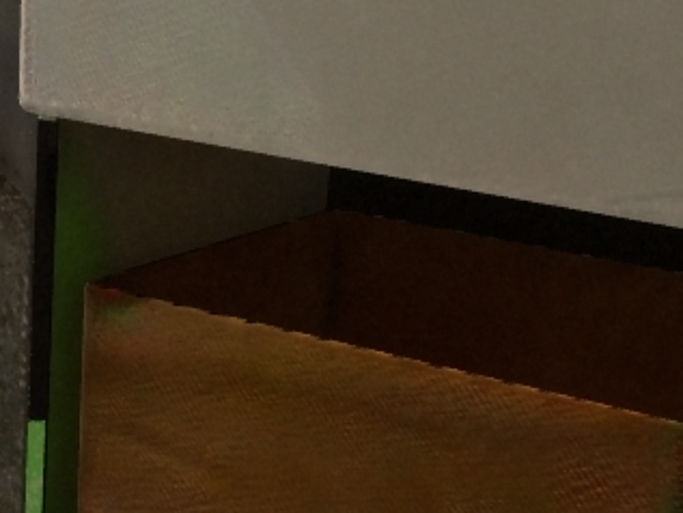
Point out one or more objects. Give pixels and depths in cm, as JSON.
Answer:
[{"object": "brown storage bin", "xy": [472, 399], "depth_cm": 52.1}]

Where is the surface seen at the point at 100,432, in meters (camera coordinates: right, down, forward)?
(-0.103, 0.075, 0.605)

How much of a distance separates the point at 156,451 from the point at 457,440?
0.452ft

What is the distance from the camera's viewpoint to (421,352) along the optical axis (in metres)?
0.785

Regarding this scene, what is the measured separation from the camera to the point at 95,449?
23.91 inches

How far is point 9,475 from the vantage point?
25.33 inches

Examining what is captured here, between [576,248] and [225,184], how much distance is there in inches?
7.56

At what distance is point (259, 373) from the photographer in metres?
0.562

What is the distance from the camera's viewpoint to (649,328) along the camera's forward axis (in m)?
0.725

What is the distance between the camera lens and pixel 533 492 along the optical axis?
1.694ft

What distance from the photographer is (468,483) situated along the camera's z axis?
52.8 cm

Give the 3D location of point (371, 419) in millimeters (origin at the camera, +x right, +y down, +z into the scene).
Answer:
(11, 62, 542)

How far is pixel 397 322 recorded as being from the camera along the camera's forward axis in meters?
0.789
